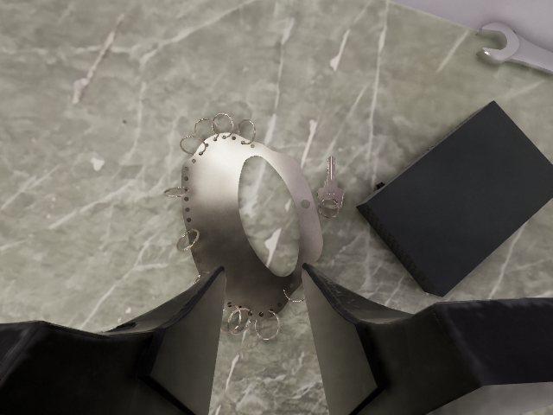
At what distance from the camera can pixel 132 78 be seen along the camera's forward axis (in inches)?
9.83

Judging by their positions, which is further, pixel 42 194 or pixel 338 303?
pixel 42 194

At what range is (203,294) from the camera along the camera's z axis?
0.334ft

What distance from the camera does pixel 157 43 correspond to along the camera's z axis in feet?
0.84

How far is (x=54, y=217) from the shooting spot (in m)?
0.23

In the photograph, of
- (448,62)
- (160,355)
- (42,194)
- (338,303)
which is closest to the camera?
(160,355)

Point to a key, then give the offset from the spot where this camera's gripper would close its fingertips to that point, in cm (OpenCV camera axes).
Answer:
[329, 192], offset (5.7, -4.6, 9.7)

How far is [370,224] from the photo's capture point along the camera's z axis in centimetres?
23.7

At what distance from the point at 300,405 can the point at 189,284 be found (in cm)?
13.9

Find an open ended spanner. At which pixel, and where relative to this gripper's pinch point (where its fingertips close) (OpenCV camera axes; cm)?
[535, 57], offset (27.8, -18.8, 12.3)

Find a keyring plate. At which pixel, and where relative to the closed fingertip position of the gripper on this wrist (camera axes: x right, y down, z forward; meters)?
[244,284], offset (-0.020, 0.036, 0.081)

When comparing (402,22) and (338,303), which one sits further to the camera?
(402,22)

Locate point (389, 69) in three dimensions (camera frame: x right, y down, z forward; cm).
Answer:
(11.7, -14.3, 26.4)

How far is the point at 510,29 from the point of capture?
26.8cm

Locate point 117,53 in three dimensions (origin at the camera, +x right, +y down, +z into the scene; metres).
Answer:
(-0.158, -0.153, 0.253)

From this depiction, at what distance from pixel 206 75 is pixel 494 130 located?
10.84 inches

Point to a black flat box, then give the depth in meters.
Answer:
(479,192), 0.222 meters

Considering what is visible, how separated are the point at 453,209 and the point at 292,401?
0.699 feet

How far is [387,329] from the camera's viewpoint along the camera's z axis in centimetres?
5.1

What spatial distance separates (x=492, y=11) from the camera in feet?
0.87
